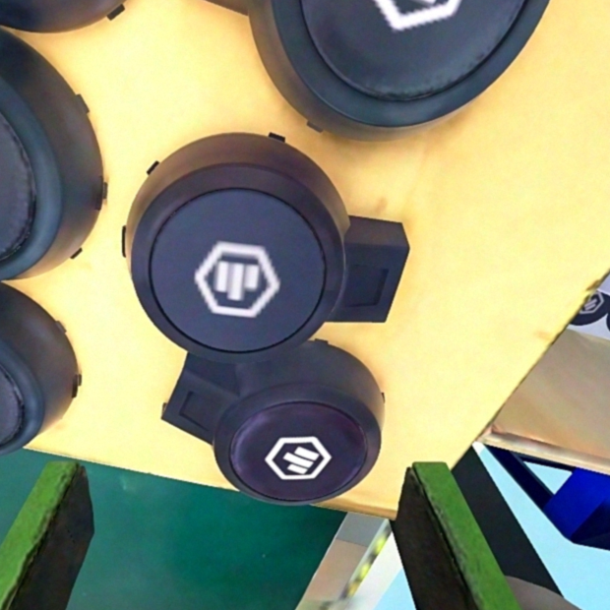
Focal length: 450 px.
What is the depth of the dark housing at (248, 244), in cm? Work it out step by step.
True size ≈ 8.6 cm
Endpoints: (132, 282), (347, 212)
Apparent size = sqrt((347 - 132)^2 + (282 - 212)^2) = 226 px
Depth = focal length * true size / apparent size = 450 * 8.6 / 226 = 17.1 cm
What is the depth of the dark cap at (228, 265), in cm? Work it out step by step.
True size ≈ 6.3 cm
Endpoints: (161, 231), (313, 308)
Apparent size = sqrt((313 - 161)^2 + (308 - 231)^2) = 170 px
Depth = focal length * true size / apparent size = 450 * 6.3 / 170 = 16.7 cm
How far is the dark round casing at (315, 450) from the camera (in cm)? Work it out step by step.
True size ≈ 6.3 cm
Endpoints: (231, 450), (365, 450)
Apparent size = 365 - 231 = 134 px
Depth = focal length * true size / apparent size = 450 * 6.3 / 134 = 21.2 cm
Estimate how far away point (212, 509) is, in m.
0.430
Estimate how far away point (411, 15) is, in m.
0.125
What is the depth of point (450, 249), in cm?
19.3
